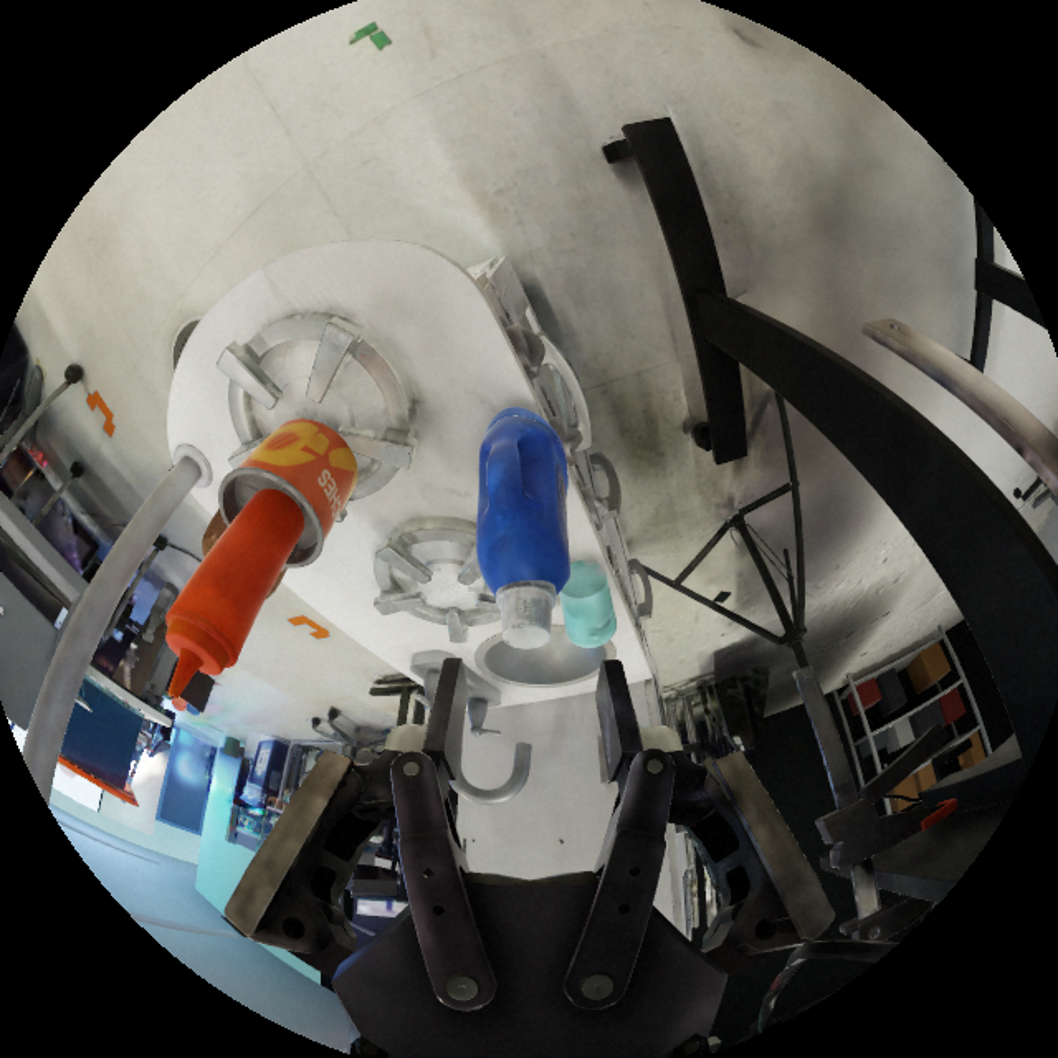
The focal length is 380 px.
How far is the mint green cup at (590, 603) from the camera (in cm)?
29.6
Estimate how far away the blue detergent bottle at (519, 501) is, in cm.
18.8
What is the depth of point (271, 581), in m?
0.142
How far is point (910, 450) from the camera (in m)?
0.158
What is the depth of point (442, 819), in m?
0.070
